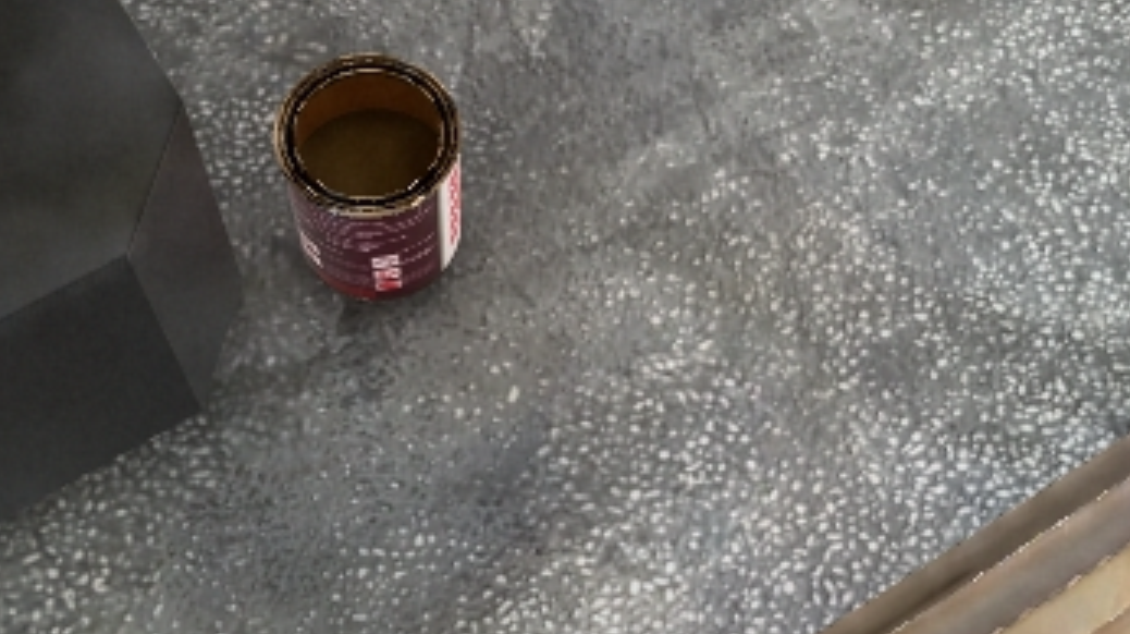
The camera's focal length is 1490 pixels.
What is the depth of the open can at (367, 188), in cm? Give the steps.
Actual size ~ 15.8 cm
Endpoints: (367, 53), (367, 300)
Size in the image = 300 - 53 = 247 px
Depth = focal length * actual size / size in the image = 1490 * 15.8 / 247 = 95.3 cm
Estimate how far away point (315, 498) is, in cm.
91.4
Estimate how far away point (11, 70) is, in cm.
72.4
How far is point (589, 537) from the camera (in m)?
0.912
